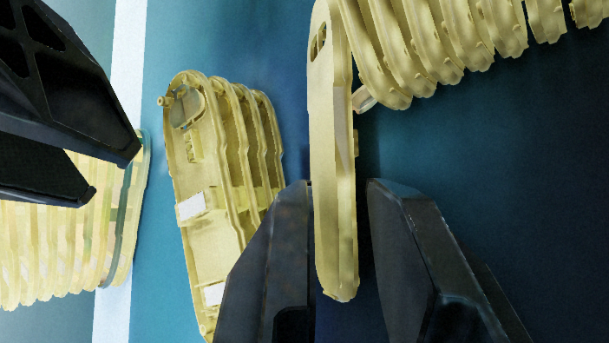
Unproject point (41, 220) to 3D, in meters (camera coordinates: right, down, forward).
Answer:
(-0.135, 0.025, 0.183)

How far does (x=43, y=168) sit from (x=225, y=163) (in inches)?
1.93

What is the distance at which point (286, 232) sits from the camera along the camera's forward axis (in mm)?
67

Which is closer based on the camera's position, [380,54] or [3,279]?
[380,54]

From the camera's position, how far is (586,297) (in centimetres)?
7.8

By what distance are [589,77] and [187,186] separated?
0.12 meters

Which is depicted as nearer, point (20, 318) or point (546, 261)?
point (546, 261)

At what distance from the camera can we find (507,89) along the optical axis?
0.09 metres

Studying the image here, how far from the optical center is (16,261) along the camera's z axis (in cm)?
17.3

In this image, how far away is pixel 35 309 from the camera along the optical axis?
350 millimetres

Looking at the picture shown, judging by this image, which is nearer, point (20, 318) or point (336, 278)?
point (336, 278)

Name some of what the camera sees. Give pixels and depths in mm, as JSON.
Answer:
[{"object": "yellow tray", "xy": [334, 253], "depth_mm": 101}]

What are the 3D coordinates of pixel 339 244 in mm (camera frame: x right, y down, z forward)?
(10, 20, 98)

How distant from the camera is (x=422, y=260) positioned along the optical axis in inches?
2.38

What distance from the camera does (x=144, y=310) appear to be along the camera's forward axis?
202 mm

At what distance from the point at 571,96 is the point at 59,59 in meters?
0.11

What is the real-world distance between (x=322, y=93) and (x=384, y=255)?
0.184ft

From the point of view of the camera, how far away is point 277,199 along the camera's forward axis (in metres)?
0.08
